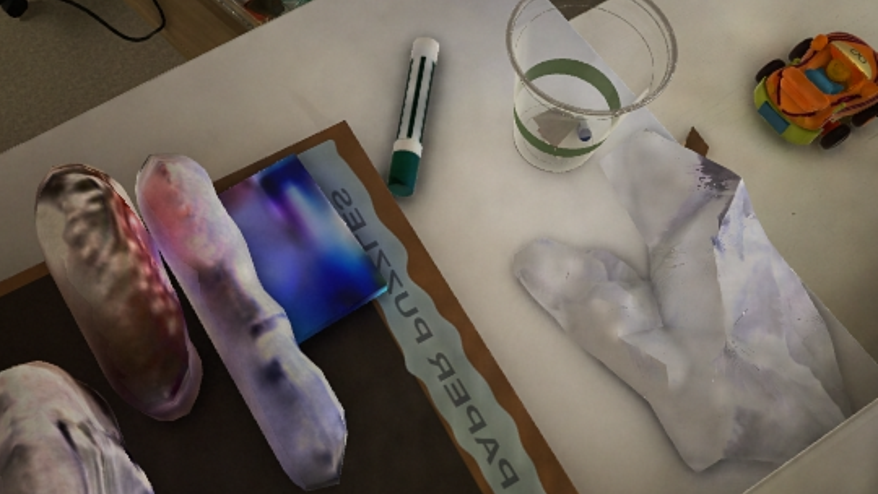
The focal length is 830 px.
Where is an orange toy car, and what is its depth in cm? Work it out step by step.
Pixel: (820, 65)
Opposite edges: (793, 48), (851, 129)
Size in pixels = √((851 - 793)² + (129 - 48)²) = 100 px
True size ≈ 9.7 cm
Depth = focal length · true size / size in pixels = 830 · 9.7 / 100 = 80.5 cm
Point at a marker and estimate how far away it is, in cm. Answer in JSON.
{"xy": [413, 88], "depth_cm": 55.8}
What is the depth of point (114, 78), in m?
1.871
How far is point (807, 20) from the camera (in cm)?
86.0
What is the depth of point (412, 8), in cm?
60.9
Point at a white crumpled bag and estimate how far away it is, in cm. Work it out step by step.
Pixel: (708, 293)
Opposite edges: (624, 380), (772, 245)
Size in pixels = √((772 - 624)² + (380 - 245)²) = 200 px
True size ≈ 12.3 cm
Depth = focal length · true size / size in pixels = 830 · 12.3 / 200 = 51.0 cm
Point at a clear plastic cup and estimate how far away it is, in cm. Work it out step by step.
Pixel: (565, 25)
Opposite edges: (518, 1), (622, 118)
Size in pixels = √((622 - 518)² + (118 - 1)²) = 157 px
True size ≈ 8.8 cm
Depth = focal length · true size / size in pixels = 830 · 8.8 / 157 = 46.5 cm
